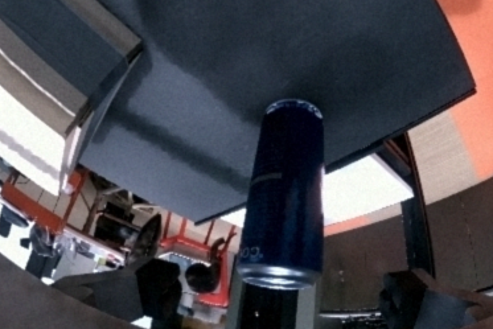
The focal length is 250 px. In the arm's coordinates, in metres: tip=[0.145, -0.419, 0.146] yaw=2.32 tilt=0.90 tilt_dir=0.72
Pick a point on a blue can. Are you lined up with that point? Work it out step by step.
Blue can: pixel (288, 223)
Going straight down, the gripper lands at: (299, 61)
Offset right in the picture ≈ 0.001 m
Offset up in the picture ≈ -0.035 m
Picture right, in the arm's axes = (cos(yaw), sin(yaw)) = (cos(2.32), sin(2.32)) = (-0.681, 0.732)
Picture up, in the arm's axes = (-sin(yaw), cos(yaw)) = (-0.732, -0.681)
Move = offset right · picture right + offset up · picture up = 0.001 · (-0.681, 0.732) + (-0.035) · (-0.732, -0.681) = (0.025, 0.025) m
Goal = tip + move = (0.145, -0.419) + (0.025, 0.025) = (0.170, -0.394) m
Length of the move = √(0.025² + 0.025²) = 0.035 m
Lined up (within 0.02 m)? 0.035 ≥ 0.02, so no
